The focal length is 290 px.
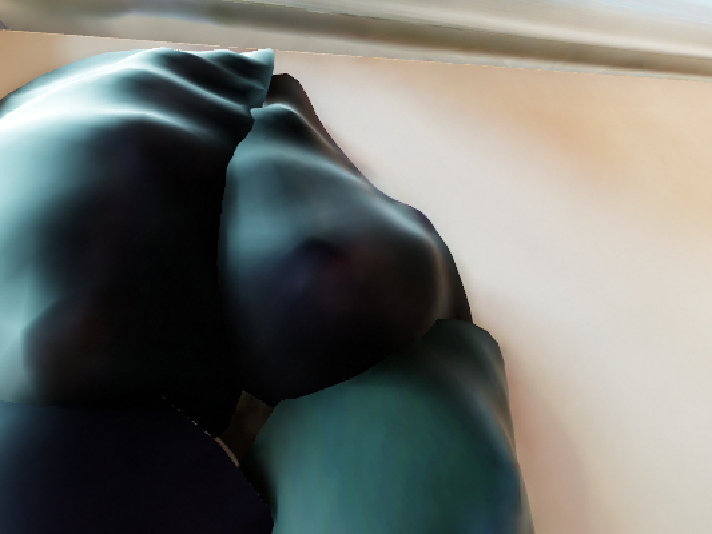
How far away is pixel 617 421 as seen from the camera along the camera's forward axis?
0.705 ft

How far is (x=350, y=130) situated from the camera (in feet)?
0.811

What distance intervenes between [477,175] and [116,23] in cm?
32.0

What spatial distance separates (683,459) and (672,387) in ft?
0.185

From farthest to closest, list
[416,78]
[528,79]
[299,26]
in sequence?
[528,79]
[416,78]
[299,26]

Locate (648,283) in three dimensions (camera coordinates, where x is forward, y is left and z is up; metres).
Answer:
(0.265, -0.297, -0.017)

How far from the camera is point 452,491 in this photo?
2.89 inches

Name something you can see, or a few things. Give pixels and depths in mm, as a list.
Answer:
- crumpled dark fabric (91, 315): 74 mm

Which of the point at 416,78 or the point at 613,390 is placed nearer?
the point at 613,390

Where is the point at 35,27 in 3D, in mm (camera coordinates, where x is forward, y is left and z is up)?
(234, 238, 180)

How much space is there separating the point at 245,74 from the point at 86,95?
83 mm

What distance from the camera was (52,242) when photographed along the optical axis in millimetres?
82

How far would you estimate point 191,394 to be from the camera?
9.7cm

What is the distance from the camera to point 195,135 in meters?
0.130

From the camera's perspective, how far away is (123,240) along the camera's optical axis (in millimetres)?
88

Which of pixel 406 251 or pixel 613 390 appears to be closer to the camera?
pixel 406 251

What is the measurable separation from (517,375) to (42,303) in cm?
25.3

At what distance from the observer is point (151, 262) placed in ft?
0.300
